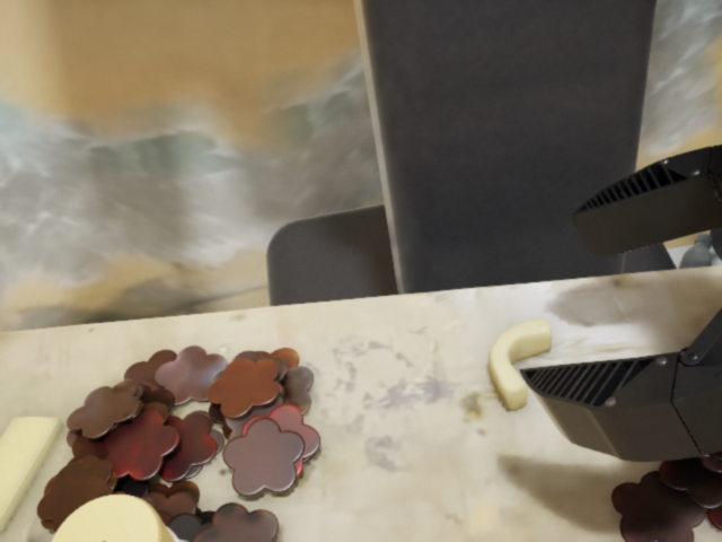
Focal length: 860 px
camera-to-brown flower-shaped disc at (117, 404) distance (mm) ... 463
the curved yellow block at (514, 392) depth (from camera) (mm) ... 431
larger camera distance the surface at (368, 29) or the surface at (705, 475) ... surface at (368, 29)
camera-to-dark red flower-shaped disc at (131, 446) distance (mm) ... 446
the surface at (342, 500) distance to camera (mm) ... 422
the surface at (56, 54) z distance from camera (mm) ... 987
